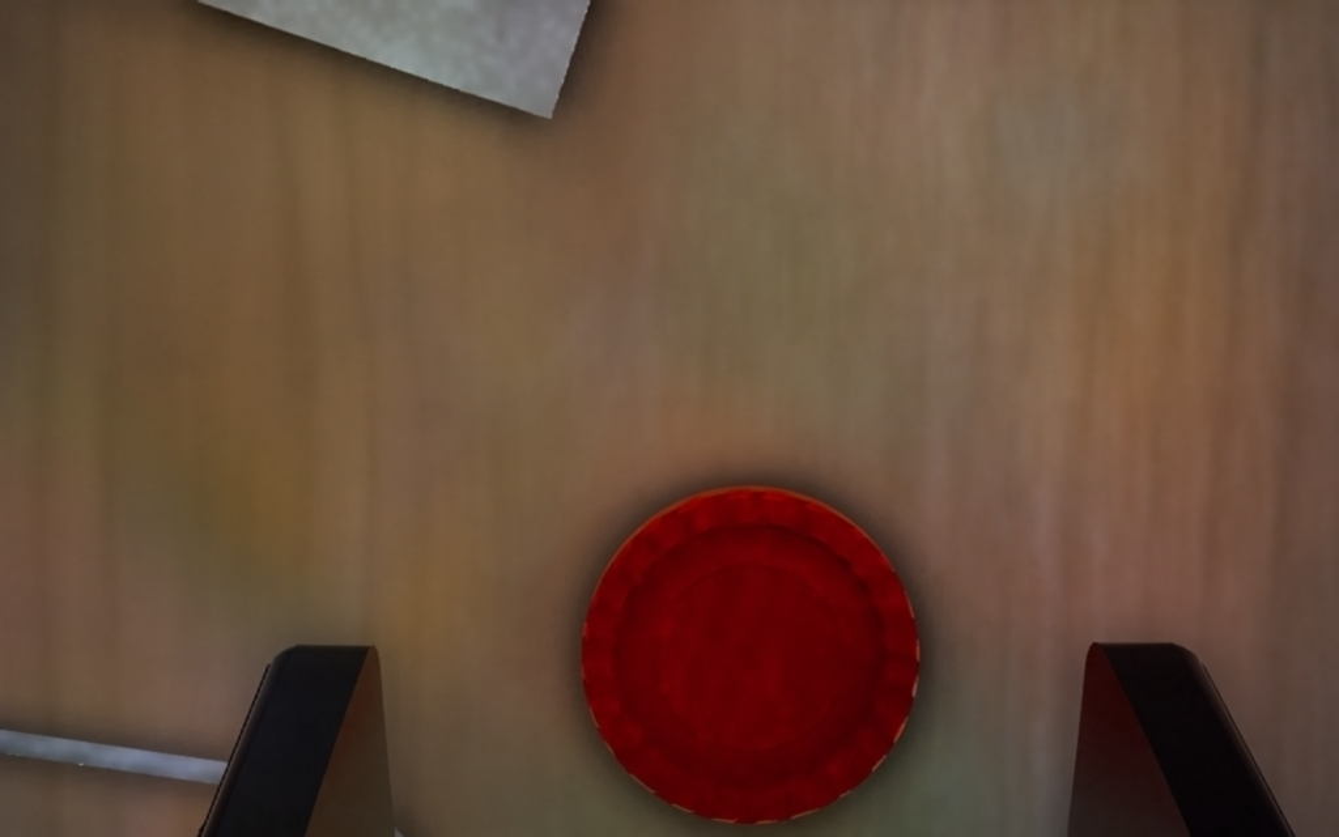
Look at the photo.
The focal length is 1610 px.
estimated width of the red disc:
0.032 metres
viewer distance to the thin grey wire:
0.157 metres
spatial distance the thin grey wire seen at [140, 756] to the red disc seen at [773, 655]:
0.063 metres
